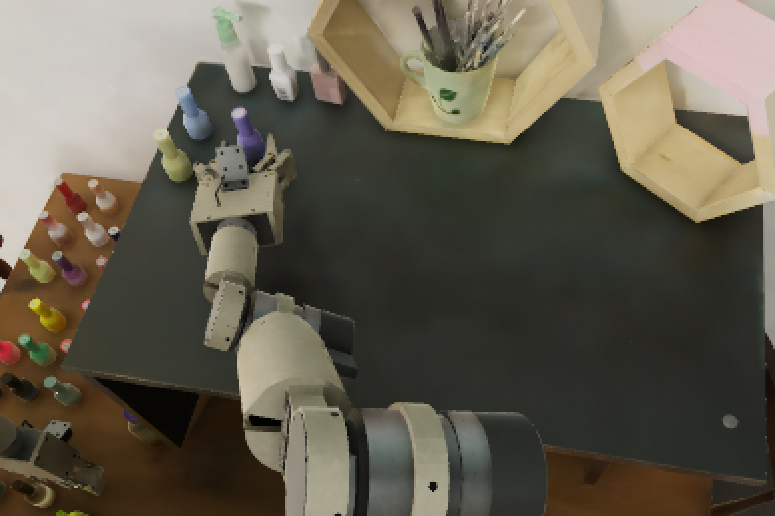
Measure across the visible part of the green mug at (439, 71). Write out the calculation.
Actual size ~ 10.9 cm
Edges: (402, 54), (487, 93)
Apparent size = sqrt((487 - 402)**2 + (93 - 54)**2) = 94 px
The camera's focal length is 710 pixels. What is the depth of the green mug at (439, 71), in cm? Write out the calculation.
Distance from the camera = focal length * actual size / apparent size = 710 * 10.9 / 94 = 82.3 cm
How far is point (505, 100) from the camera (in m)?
0.870
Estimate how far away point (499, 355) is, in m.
0.737
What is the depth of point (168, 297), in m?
0.792
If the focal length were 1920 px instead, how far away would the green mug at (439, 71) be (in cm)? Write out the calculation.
Distance from the camera = focal length * actual size / apparent size = 1920 * 10.9 / 94 = 222.6 cm
